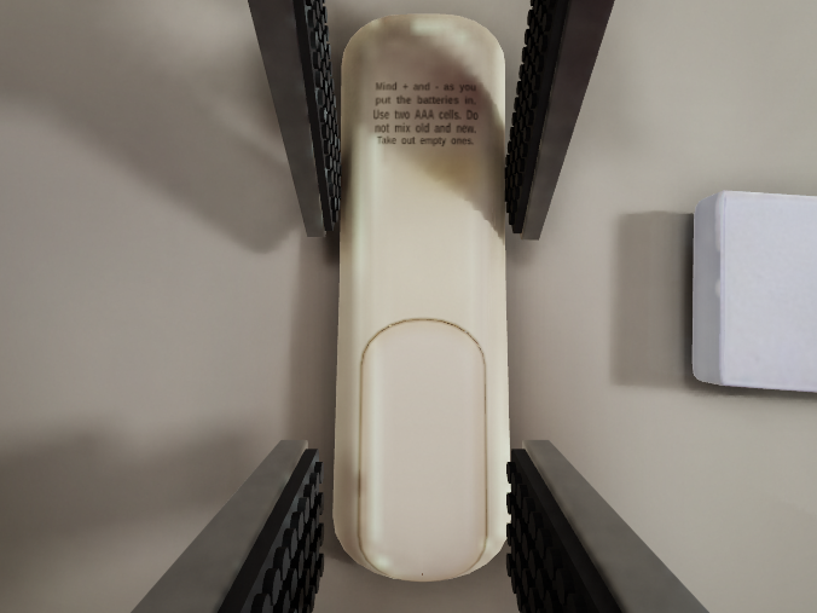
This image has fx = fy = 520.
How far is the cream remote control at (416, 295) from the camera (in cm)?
13.1
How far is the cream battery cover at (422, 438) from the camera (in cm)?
12.1
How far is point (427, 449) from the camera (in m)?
0.120
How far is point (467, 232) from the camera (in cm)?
12.9
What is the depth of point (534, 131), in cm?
11.0
